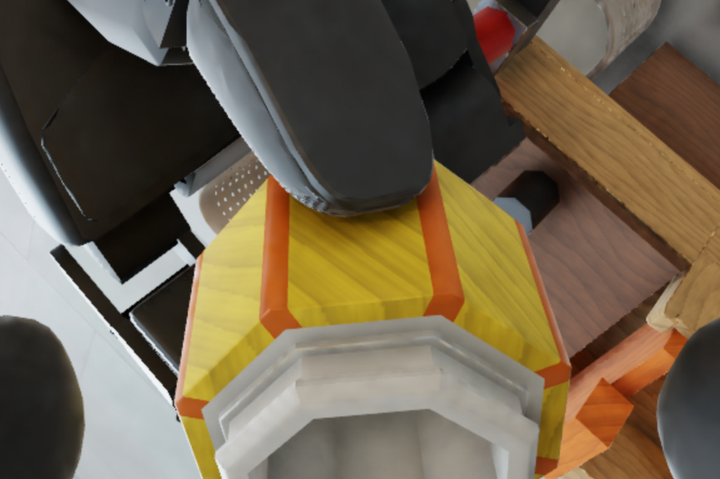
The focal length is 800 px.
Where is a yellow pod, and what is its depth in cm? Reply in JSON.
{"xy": [337, 400], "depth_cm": 8.1}
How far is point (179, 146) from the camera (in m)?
0.161
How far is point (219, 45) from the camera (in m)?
0.090
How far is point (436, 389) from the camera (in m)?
0.081
